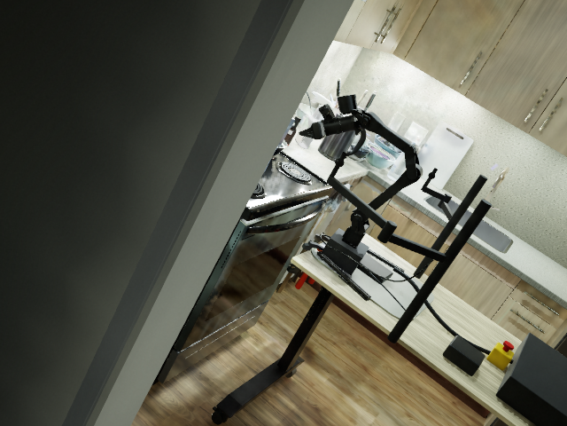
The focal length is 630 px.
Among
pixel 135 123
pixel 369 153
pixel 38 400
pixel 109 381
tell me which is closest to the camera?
pixel 135 123

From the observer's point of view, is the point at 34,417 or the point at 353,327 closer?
the point at 34,417

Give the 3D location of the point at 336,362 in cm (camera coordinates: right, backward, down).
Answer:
(28.1, -334.8, 79.4)

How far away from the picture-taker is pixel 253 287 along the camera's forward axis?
2.748 meters

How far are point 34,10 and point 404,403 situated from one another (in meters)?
2.805

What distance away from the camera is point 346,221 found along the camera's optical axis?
3.742 m

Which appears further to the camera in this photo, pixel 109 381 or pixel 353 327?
pixel 353 327

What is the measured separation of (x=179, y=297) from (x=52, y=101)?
42.3 cm

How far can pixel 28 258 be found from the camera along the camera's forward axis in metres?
1.221

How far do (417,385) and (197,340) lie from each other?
1561 mm

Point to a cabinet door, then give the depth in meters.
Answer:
(448,41), 3.587 meters

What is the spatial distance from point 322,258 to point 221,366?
862 millimetres

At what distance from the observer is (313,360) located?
3.261 meters

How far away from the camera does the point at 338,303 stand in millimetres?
3877

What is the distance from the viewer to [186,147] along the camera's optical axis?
40.02 inches

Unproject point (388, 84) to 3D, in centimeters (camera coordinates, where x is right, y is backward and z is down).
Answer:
(68.3, -409.0, -83.2)

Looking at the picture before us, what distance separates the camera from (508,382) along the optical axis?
204.8 cm

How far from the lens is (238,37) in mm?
946
